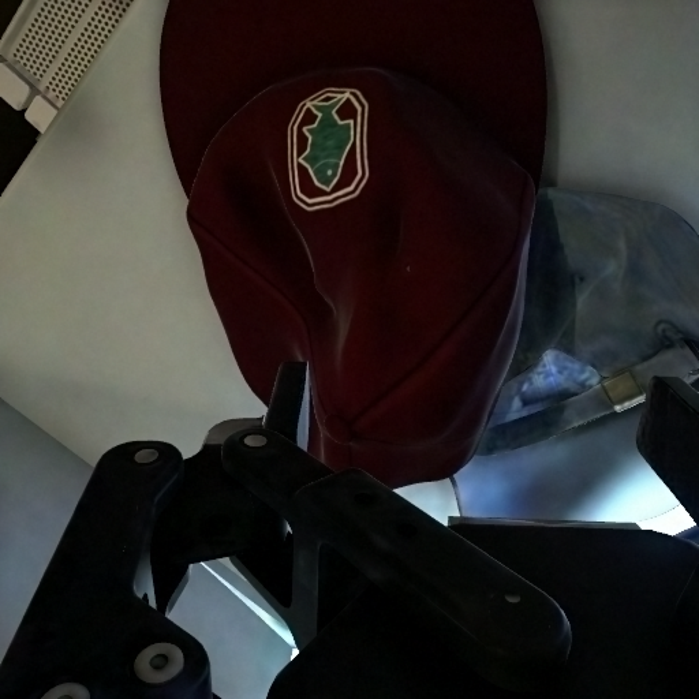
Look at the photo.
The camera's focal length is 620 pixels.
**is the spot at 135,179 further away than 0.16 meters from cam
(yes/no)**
yes

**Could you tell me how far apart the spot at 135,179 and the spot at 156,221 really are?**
approximately 0.025 meters

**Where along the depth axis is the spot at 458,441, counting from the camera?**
approximately 0.268 meters

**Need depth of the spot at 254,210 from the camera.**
approximately 0.296 meters

